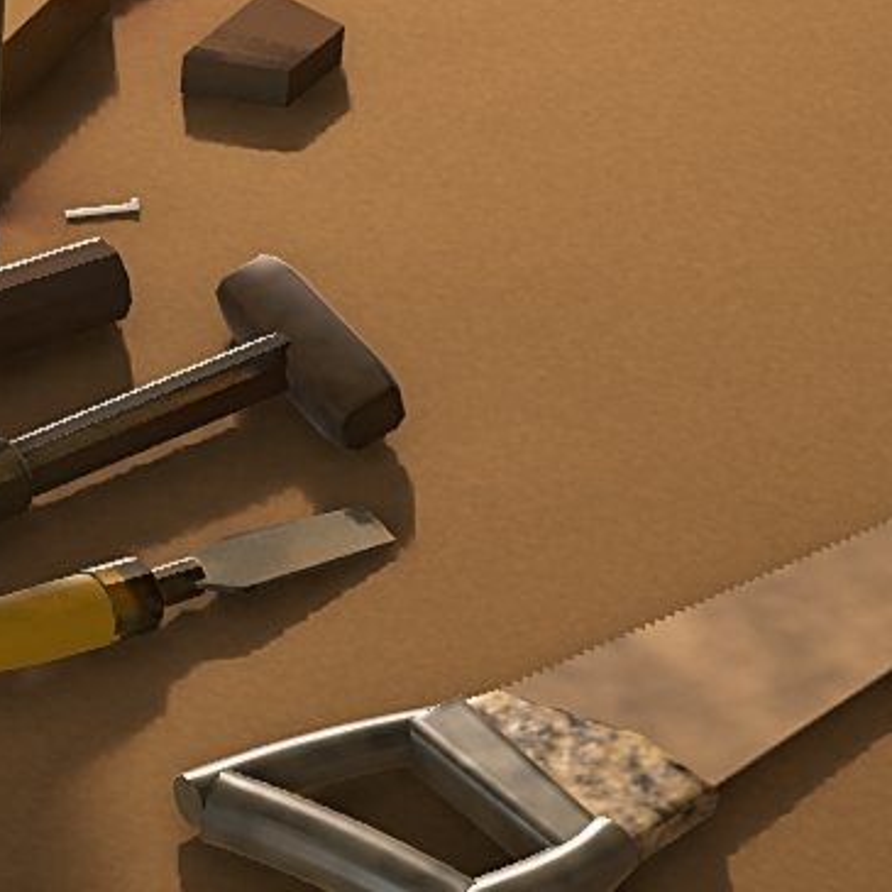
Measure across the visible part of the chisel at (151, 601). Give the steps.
Physical size ≈ 2.5 cm
Edges: (139, 559), (158, 624)
Apparent size = √((158 - 139)² + (624 - 559)²) = 68 px
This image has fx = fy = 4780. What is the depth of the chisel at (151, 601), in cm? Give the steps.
Distance = focal length · physical size / apparent size = 4780 · 2.5 / 68 = 175.7 cm
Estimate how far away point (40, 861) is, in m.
1.711
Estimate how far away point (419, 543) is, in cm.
186.1
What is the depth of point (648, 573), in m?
1.853
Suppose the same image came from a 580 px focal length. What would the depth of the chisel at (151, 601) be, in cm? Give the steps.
Distance = focal length · physical size / apparent size = 580 · 2.5 / 68 = 21.3 cm
